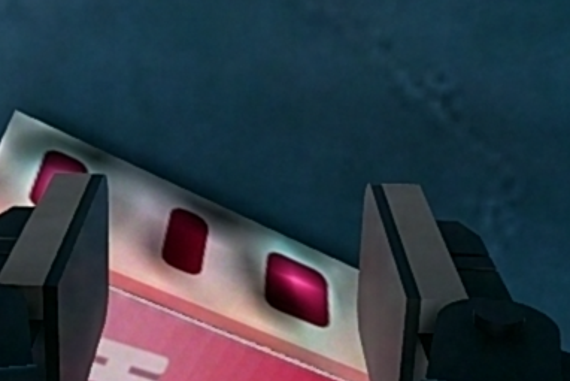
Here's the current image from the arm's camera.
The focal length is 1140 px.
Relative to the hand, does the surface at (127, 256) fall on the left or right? I'd say left.
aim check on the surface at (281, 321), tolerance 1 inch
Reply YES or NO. NO
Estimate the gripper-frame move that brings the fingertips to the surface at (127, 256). It's 2.3 centimeters left, 3.0 centimeters down and 6.8 centimeters forward.
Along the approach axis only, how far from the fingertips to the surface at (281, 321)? Still 6.8 centimeters.
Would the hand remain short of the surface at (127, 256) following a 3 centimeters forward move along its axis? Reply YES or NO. YES
